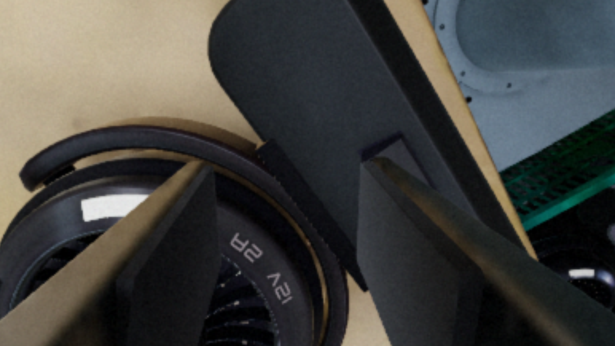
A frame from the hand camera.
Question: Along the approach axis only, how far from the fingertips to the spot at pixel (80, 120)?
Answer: 157 millimeters

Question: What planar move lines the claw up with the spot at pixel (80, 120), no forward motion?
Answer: left by 139 millimeters, up by 4 millimeters

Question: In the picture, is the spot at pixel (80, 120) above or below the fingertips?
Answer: above

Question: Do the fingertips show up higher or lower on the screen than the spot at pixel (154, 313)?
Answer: higher

